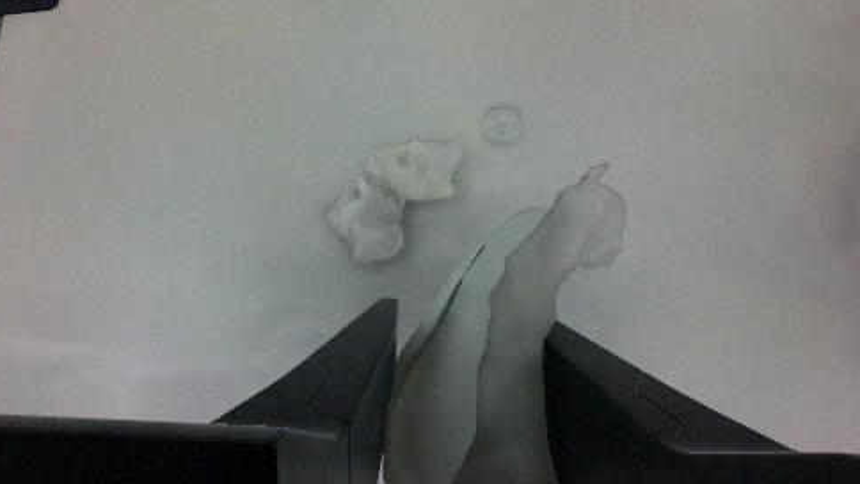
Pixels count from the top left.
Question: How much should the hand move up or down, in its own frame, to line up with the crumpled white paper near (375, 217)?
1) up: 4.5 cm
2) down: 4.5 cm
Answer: 2) down: 4.5 cm

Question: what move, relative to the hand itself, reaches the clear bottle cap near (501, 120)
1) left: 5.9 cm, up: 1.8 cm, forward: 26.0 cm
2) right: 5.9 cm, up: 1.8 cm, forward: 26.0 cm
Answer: 2) right: 5.9 cm, up: 1.8 cm, forward: 26.0 cm

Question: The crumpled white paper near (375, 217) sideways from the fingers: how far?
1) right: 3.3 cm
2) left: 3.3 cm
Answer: 2) left: 3.3 cm

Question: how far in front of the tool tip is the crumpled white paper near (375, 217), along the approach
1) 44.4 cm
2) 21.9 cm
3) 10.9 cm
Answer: 2) 21.9 cm

